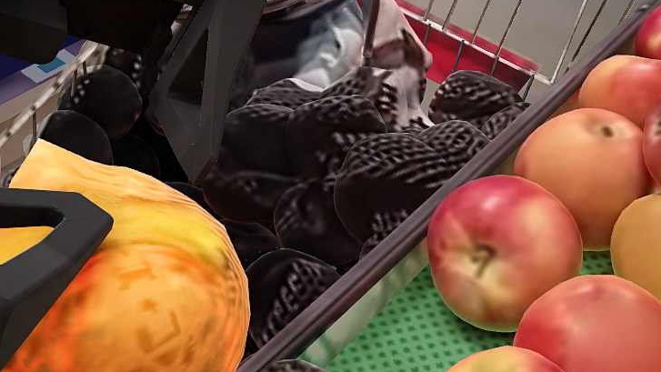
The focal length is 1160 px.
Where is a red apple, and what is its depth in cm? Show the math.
Pixel: (481, 246)
Edge pixels: (441, 298), (556, 197)
Apparent span = √((556 − 441)² + (298 − 197)²) = 153 px
Actual span ≈ 7.5 cm
Distance = focal length × actual span / apparent span = 1160 × 7.5 / 153 = 56.9 cm
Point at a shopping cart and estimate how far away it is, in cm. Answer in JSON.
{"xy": [472, 51], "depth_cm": 121.3}
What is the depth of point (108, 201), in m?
0.32
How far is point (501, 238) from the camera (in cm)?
55.4
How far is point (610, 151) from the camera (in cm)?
59.8
